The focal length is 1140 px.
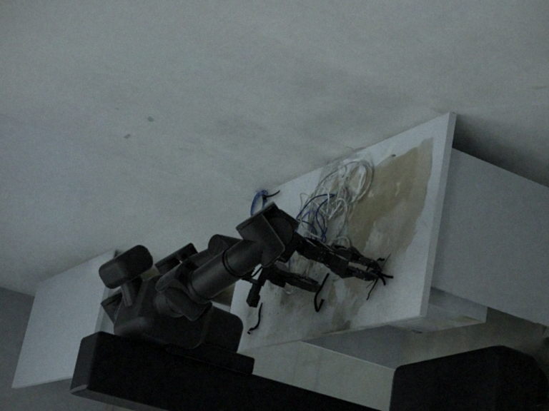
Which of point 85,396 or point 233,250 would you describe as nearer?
point 233,250

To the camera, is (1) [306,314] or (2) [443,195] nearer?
(2) [443,195]

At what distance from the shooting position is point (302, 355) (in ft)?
16.658

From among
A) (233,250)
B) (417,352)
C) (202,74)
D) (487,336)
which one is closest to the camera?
(233,250)

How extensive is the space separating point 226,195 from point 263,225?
1615 millimetres

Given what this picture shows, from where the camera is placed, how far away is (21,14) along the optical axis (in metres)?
3.180

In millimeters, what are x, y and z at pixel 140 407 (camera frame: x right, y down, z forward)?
(-369, 555, 3135)

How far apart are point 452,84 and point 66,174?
1987mm

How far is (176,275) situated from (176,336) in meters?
0.233

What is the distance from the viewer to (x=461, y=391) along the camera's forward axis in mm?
3551

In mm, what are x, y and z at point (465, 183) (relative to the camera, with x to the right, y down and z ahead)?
(553, -63, 3295)

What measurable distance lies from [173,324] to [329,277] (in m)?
0.647

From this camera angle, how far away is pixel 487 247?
3.285 m

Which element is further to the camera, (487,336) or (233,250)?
(487,336)

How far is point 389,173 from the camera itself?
3453 mm

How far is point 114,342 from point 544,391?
1380 millimetres

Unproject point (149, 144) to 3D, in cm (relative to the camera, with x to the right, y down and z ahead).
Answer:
(-43.8, -21.3, 397.7)

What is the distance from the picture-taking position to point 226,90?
3.413 m

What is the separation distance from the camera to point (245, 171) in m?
4.058

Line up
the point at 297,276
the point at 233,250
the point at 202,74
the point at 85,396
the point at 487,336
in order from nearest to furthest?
the point at 233,250 → the point at 85,396 → the point at 202,74 → the point at 297,276 → the point at 487,336

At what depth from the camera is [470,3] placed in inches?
107.06

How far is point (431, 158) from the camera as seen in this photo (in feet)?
10.725

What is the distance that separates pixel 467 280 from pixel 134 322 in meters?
0.942
